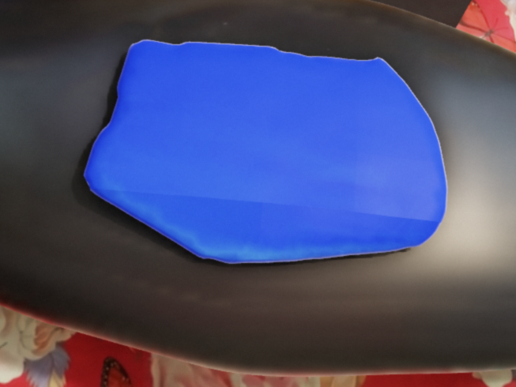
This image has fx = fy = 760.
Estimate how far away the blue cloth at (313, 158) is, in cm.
59.2
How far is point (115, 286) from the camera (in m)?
0.61
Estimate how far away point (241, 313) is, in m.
0.59
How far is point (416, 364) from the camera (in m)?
0.61
